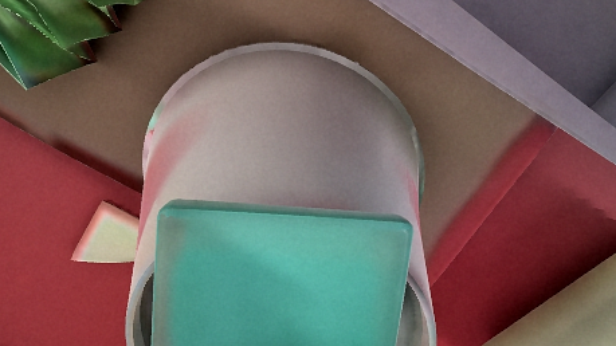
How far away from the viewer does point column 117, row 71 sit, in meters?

Around 0.189 m.

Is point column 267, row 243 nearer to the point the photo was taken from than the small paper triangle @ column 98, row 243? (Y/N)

Y.

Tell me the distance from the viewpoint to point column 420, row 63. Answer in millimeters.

Maybe 188 mm.

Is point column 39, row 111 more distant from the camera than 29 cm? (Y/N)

N.

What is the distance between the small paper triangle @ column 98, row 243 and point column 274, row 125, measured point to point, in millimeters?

Roughly 92 mm in a straight line.

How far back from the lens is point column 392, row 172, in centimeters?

14.9 cm or so.

